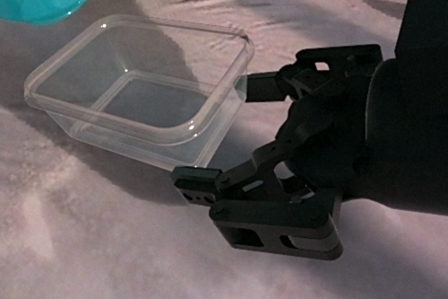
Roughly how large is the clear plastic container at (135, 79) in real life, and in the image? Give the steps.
True size ≈ 14.0 cm
Opposite edges: (58, 51), (239, 111)
Size in the image = √((239 - 58)² + (111 - 51)²) = 191 px
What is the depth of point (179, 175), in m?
0.21
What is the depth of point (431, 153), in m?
0.14
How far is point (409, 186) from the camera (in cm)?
15.1
